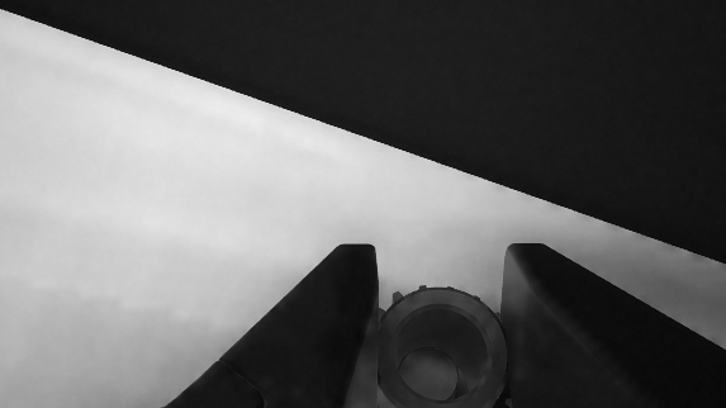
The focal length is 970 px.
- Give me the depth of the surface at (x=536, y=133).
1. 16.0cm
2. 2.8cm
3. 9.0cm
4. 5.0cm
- 1
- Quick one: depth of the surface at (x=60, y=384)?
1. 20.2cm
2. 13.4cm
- 2
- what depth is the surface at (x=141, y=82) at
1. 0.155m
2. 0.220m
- 1
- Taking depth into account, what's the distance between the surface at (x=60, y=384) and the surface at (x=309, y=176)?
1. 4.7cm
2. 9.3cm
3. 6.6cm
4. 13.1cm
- 1
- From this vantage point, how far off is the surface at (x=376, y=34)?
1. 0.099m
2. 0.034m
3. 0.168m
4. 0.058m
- 3
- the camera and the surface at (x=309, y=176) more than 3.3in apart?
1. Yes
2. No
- 1
